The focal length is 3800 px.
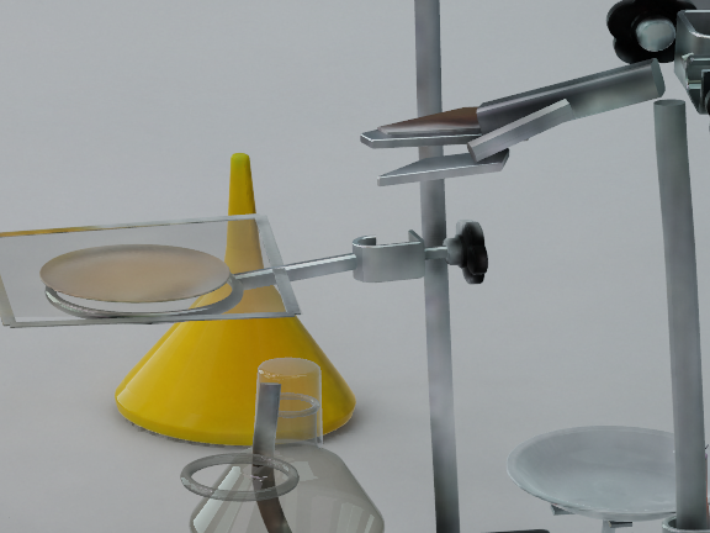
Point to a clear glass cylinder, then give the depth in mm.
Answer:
(290,371), 1494 mm

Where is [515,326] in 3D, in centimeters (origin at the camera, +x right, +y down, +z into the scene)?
(8.1, 3.0, 190.6)

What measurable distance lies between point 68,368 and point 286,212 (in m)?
0.29

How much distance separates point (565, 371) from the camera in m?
1.84

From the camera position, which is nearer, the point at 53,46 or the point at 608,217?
the point at 608,217

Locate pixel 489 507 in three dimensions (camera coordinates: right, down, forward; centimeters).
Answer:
(5.9, 10.5, 166.2)

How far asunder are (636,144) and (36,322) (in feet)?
3.00

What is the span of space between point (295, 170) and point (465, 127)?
1.00m

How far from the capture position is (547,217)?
6.855ft

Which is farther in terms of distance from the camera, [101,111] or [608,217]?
[101,111]

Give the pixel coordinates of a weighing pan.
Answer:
(608,489)

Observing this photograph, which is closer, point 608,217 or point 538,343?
point 538,343

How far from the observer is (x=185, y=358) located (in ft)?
5.74

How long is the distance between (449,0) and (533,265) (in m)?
0.60

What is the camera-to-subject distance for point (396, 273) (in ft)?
4.76

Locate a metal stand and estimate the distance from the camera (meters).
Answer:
(684,35), 1.165 meters

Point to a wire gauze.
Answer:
[10, 268]

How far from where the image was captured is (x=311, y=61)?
2412 millimetres

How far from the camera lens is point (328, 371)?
1761mm

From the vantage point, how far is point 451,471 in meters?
1.51

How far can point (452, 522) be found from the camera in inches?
59.96
